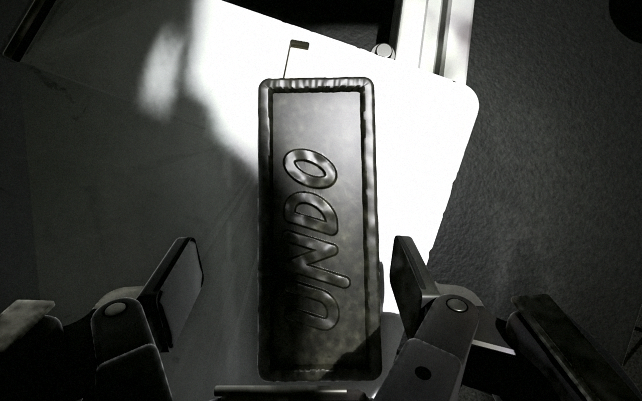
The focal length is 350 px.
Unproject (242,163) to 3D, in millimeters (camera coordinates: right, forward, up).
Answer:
(-39, 172, 19)

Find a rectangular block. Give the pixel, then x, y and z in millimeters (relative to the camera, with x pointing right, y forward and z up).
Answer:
(325, 235), at (2, 142, -14)

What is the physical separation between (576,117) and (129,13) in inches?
11.61

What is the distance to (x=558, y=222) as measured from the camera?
23.9cm

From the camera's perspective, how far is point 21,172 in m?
0.17

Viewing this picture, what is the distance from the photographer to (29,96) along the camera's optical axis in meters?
0.17

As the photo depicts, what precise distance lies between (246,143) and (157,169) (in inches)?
1.81

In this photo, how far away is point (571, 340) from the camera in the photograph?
0.08 metres

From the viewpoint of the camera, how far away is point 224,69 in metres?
0.18

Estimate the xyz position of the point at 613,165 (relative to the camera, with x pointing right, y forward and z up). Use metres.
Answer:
(0.207, 0.245, 0.025)

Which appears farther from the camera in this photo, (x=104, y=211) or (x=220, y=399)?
(x=104, y=211)

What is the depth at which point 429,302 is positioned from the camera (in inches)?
3.93

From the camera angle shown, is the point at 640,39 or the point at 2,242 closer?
the point at 2,242

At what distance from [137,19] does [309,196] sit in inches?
5.24

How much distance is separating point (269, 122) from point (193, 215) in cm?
6.3

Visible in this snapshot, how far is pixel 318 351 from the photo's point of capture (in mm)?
138

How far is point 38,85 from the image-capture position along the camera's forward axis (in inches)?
6.92

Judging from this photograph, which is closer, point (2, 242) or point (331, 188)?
point (331, 188)
